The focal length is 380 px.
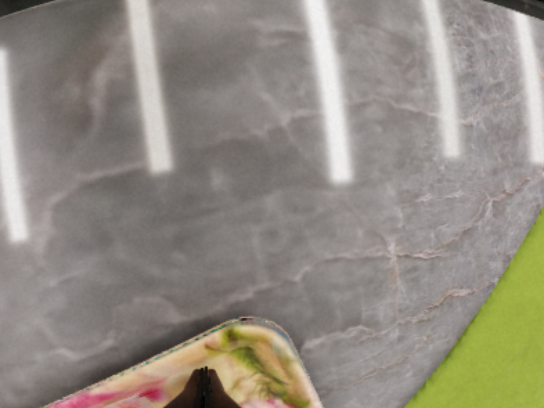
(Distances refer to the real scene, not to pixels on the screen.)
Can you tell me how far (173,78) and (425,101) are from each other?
0.120m

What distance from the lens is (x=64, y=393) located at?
6.13 inches

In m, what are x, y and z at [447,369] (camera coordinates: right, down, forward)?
(0.109, 0.093, 0.197)

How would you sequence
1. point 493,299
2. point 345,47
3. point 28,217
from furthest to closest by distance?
point 493,299 > point 345,47 > point 28,217

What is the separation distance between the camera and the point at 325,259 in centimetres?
17.5

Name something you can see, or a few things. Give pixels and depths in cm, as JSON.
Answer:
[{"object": "green napkin", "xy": [512, 331], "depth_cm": 20.7}]

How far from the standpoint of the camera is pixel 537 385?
21.9 centimetres

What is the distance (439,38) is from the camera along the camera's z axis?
178mm

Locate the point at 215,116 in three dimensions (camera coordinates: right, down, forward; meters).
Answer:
(-0.023, -0.038, 0.160)

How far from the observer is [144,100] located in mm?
153

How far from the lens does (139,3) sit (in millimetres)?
148

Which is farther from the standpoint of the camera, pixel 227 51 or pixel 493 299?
pixel 493 299

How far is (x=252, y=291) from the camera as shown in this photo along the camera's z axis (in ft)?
0.558

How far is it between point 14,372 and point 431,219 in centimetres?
23.0

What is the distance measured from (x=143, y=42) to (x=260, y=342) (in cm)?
14.1

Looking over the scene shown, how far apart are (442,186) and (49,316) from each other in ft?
0.673

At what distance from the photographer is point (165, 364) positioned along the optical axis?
0.148m
